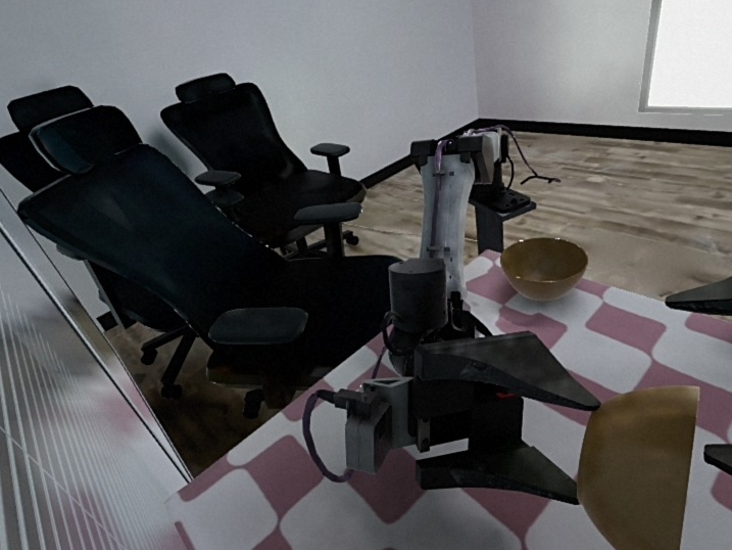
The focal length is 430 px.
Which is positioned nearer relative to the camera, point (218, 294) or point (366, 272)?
point (218, 294)

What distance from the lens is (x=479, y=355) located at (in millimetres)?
321

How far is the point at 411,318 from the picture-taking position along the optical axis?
41.3cm

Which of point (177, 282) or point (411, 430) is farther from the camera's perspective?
point (177, 282)

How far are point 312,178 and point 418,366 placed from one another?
1.803 metres

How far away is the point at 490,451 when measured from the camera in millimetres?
361

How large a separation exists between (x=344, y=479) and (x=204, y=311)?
88.5 cm

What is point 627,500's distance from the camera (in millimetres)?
236

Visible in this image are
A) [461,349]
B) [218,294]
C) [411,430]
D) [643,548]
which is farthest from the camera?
[218,294]

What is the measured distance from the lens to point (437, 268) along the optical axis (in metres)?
0.413

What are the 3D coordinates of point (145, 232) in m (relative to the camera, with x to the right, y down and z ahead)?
(-0.610, -0.118, 1.207)

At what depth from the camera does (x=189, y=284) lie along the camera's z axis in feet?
3.952

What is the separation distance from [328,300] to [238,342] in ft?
1.244

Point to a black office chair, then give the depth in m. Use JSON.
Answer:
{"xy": [340, 304], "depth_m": 1.255}

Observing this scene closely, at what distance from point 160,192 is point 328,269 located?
1.827 feet

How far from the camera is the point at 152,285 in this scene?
1.106 metres

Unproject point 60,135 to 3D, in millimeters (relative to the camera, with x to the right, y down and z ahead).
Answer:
(-758, -347, 1083)

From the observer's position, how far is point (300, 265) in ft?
4.856

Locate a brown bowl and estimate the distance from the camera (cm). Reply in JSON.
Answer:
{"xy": [627, 432], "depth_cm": 24.9}
